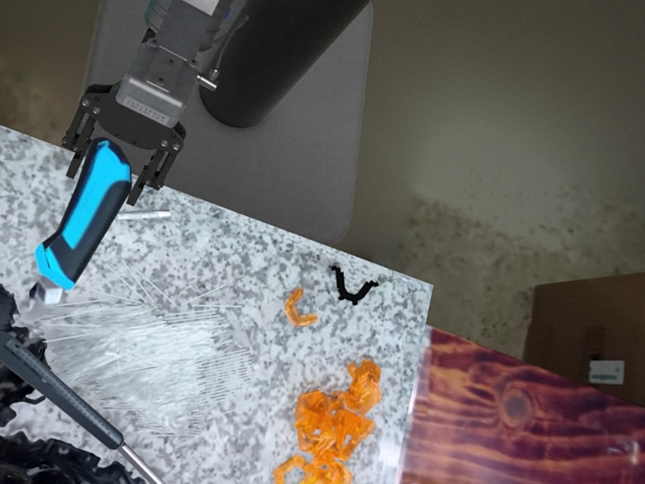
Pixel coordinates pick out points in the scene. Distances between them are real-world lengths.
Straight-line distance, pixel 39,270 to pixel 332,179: 78.4 cm.
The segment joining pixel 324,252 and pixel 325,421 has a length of 17.3 cm.
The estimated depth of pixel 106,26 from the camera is 131.8 cm.
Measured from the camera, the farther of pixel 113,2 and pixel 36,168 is pixel 113,2.
